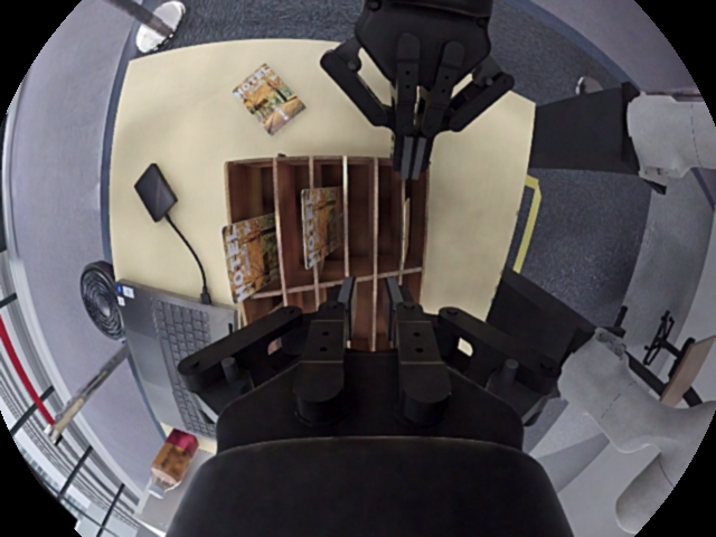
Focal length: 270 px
<question>Measured from the camera, is the point at column 270, row 13 farther than the small card at column 271, row 100? (yes/no)</question>
<answer>yes</answer>
<question>I need the depth offset of the point at column 599, row 103 relative to the point at column 166, row 87, please. In meters, please. Leave out the unit.</question>
<answer>0.065</answer>
<question>Of the small black adapter at column 154, row 185 and the point at column 197, row 327, which has the smaller depth?</question>
<answer>small black adapter at column 154, row 185</answer>
<question>Please estimate how far the small card at column 271, row 100 lies from the point at column 270, row 13. In meters, please. Leave out the unit.</question>
<answer>1.045</answer>
